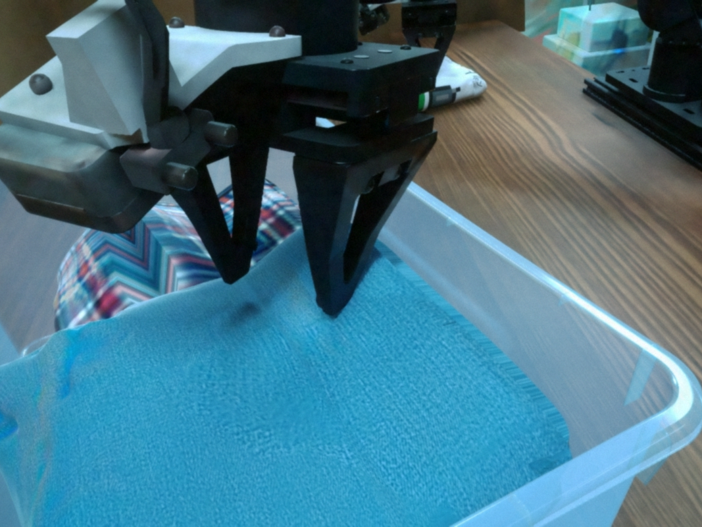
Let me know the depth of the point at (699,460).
about 341 mm
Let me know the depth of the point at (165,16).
about 1076 mm
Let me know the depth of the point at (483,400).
about 201 mm
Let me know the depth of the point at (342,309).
about 254 mm
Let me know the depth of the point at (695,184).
about 600 mm
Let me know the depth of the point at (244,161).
about 266 mm
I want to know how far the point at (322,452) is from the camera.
about 204 mm
